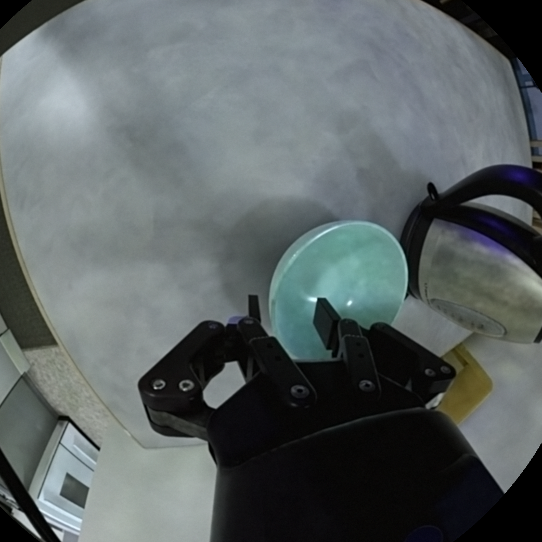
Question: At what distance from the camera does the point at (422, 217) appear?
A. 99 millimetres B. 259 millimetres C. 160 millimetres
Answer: B.

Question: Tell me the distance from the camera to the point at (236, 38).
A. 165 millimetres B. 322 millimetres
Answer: A.

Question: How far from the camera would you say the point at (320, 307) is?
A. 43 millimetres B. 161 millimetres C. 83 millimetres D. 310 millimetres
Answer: B.

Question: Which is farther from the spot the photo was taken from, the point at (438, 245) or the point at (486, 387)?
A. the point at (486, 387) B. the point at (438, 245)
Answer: A.

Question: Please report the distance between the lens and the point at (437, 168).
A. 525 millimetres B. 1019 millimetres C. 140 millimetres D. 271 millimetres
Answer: D.

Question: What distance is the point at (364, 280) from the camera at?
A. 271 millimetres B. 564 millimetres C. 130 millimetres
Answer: A.

